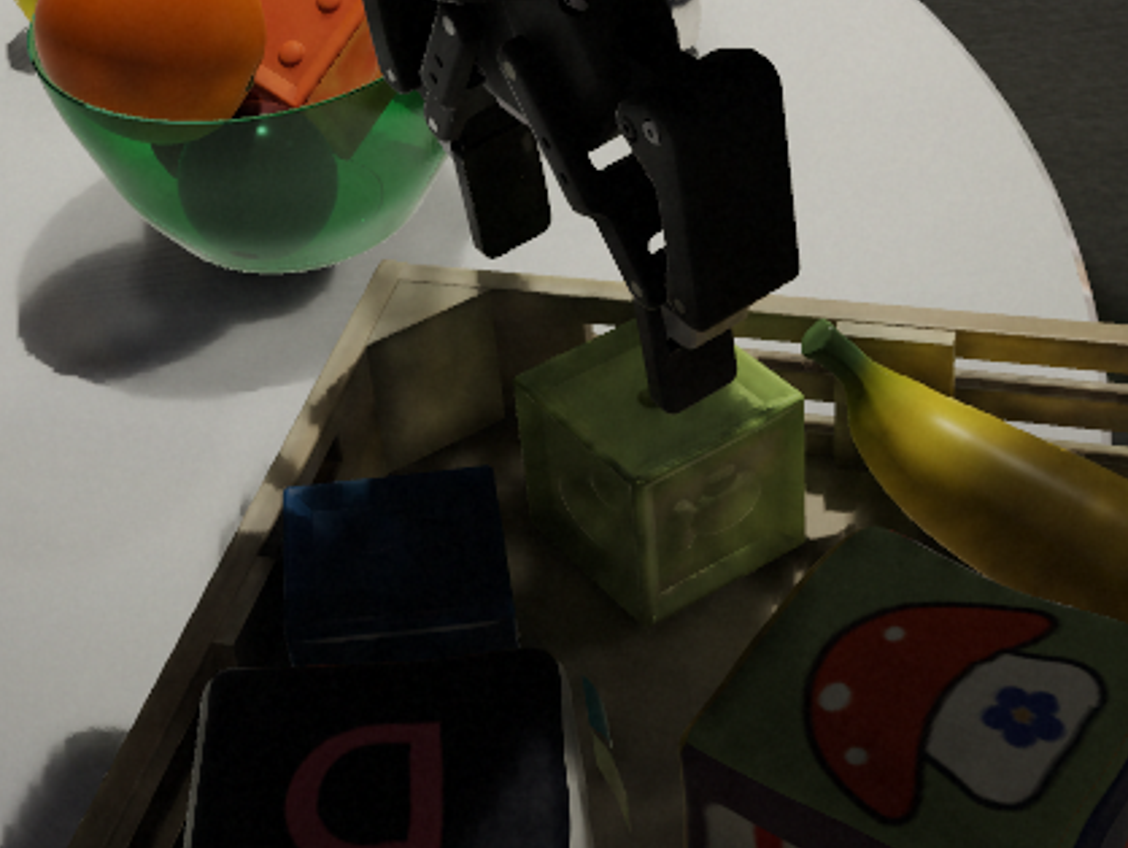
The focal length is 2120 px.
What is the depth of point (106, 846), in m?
0.467
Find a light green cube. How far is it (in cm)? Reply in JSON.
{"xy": [597, 482], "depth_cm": 54.9}
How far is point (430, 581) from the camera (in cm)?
51.1
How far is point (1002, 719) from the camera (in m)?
0.414
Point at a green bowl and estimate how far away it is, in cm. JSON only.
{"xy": [219, 206], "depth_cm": 66.8}
